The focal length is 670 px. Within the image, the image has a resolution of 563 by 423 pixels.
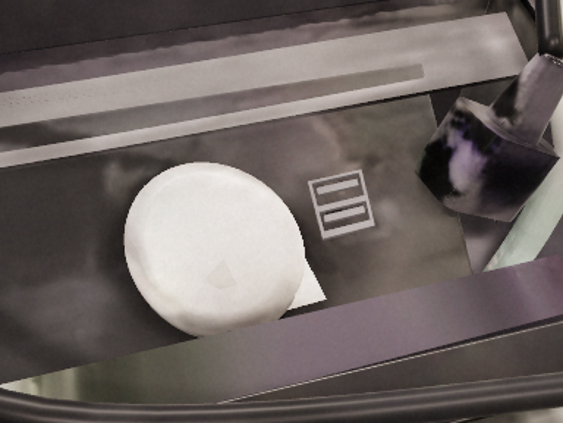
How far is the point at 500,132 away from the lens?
0.502 feet

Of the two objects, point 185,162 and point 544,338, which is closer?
point 544,338

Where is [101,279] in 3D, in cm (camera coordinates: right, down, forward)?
(-4.1, 1.6, 15.5)

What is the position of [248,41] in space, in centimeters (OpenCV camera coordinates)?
(-1.0, -4.9, 19.6)

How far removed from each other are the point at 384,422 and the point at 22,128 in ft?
0.350

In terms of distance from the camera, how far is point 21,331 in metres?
0.152

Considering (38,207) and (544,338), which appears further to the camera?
(38,207)

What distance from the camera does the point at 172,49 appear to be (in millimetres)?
192

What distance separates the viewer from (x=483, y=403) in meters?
0.110

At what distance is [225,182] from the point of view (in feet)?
0.469

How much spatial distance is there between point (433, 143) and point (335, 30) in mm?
56

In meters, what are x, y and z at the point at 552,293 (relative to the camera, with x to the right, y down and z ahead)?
(0.058, 0.017, 0.141)

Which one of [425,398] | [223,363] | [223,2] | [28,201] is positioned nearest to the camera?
[425,398]

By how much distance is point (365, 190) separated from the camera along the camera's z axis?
162 mm

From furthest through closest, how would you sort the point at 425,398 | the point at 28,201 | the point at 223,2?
the point at 223,2 > the point at 28,201 > the point at 425,398

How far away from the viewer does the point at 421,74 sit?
6.82 inches

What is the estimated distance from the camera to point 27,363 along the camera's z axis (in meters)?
0.151

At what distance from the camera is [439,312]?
0.138m

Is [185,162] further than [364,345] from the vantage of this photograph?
Yes

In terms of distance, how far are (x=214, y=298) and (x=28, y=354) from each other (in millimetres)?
46

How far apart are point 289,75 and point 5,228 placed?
0.078 meters

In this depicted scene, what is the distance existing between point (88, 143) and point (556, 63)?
0.109 metres

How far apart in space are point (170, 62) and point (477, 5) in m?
0.095
